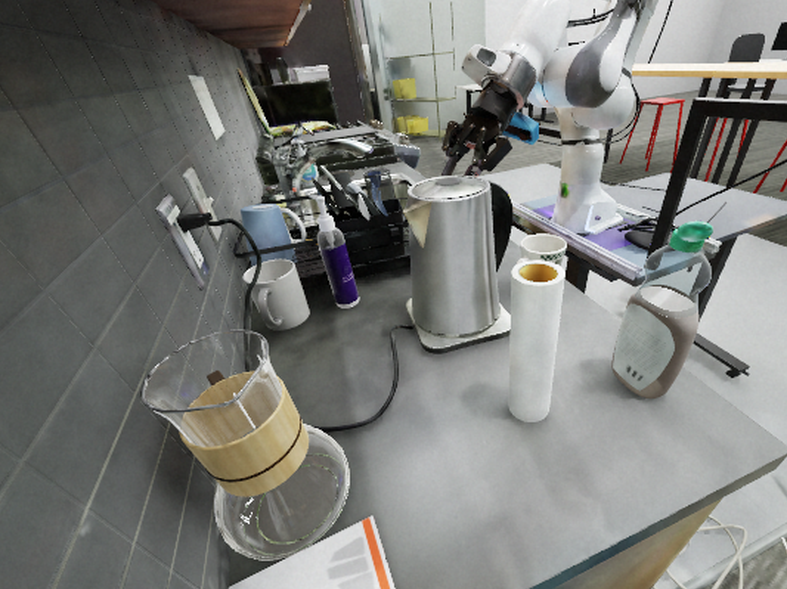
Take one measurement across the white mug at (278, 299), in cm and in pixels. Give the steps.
Real size: about 13.4 cm
Endpoints: (266, 261), (289, 329)
Size in the image = sqrt((289 - 266)^2 + (329 - 261)^2) = 72 px
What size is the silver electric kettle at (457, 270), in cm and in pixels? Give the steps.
Real size: about 24.3 cm
Endpoints: (457, 175), (457, 337)
Size in the image = 337 - 175 = 162 px
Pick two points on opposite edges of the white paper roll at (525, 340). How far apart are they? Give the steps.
Real size: about 5.0 cm
Endpoints: (509, 340), (556, 341)
Size in the image = sqrt((556 - 509)^2 + (341 - 340)^2) = 47 px
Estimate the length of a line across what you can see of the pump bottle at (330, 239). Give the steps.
Real size: about 21.1 cm
Endpoints: (318, 196), (349, 307)
Size in the image = sqrt((349 - 318)^2 + (307 - 196)^2) = 115 px
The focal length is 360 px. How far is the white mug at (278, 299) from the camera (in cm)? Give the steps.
Distance = focal length * real size / size in the image = 360 * 13.4 / 72 = 67.0 cm
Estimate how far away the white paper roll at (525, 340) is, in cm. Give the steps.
Distance = focal length * real size / size in the image = 360 * 5.0 / 47 = 38.3 cm
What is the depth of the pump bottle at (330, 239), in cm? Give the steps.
Distance = focal length * real size / size in the image = 360 * 21.1 / 115 = 66.1 cm
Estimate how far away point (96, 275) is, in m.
0.28
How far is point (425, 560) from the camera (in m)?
0.34
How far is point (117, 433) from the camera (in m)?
0.25
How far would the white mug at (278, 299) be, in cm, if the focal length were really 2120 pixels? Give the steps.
Distance = focal length * real size / size in the image = 2120 * 13.4 / 72 = 394.6 cm
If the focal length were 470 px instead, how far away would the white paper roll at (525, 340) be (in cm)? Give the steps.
Distance = focal length * real size / size in the image = 470 * 5.0 / 47 = 50.0 cm
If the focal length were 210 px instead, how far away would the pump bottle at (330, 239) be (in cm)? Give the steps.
Distance = focal length * real size / size in the image = 210 * 21.1 / 115 = 38.5 cm
